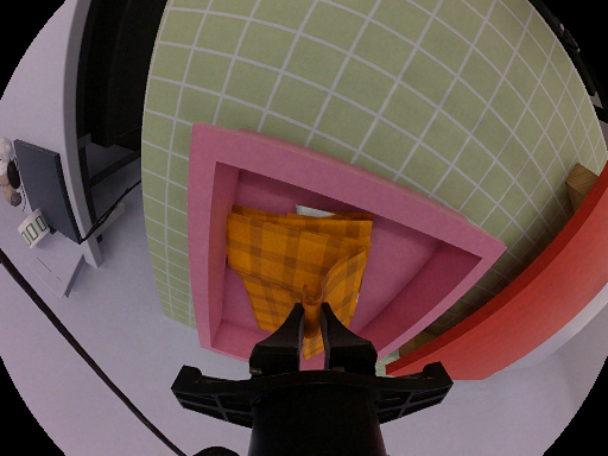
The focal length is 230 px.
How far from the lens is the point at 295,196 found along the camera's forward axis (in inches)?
8.83

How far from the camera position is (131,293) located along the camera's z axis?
0.45 m

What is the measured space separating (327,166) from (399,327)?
237 millimetres

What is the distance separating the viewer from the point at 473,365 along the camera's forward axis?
31.8 cm

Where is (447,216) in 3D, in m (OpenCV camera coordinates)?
(0.108, -0.009, 0.148)

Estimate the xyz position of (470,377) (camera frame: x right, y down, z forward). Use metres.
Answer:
(0.420, 0.375, 0.373)

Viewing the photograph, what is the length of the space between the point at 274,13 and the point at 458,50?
16.2 cm

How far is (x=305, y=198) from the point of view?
0.23m

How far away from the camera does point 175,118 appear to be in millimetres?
187

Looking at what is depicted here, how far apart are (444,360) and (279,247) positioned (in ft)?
1.12

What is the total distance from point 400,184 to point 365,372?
0.562ft

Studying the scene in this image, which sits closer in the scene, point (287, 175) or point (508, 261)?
point (287, 175)

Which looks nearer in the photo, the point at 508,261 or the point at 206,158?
the point at 206,158

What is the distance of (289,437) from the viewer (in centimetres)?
5.3

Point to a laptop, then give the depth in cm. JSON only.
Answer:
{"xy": [63, 223], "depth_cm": 31.6}

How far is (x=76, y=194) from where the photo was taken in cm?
29.4

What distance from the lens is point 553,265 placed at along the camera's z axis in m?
0.15
